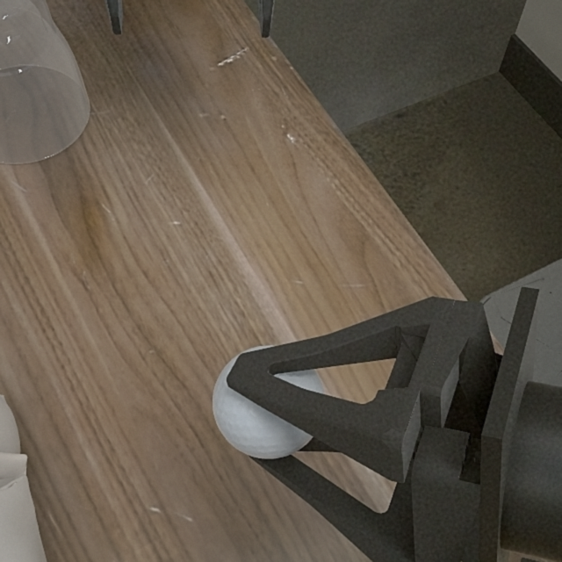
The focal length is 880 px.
How far away from the viewer does the spot at pixel (398, 488) sit (centimeters)?
32.5

From where the camera is, is the spot at pixel (430, 30) the more distant one compared to the spot at pixel (445, 507)? Write 1 for yes and 0 for no.
1

What's the z-distance of the spot at pixel (24, 551) from the camera (centimeters)?
41.4

how far between the spot at pixel (398, 488) and the spot at pixel (445, 507)
Report lengths in centimeters.
5.0

how far away is the spot at pixel (316, 77) from the spot at pixel (430, 30)
Report lengths in centimeters.
24.7

From where this photo was taken, how far away is the spot at pixel (461, 223) (centimeters)?
166.6

what is distance of the spot at pixel (316, 77) to the camera
Report lengths in centimeters.
160.2

What is the distance between the camera and the spot at pixel (522, 517) (centimeters)?
27.3

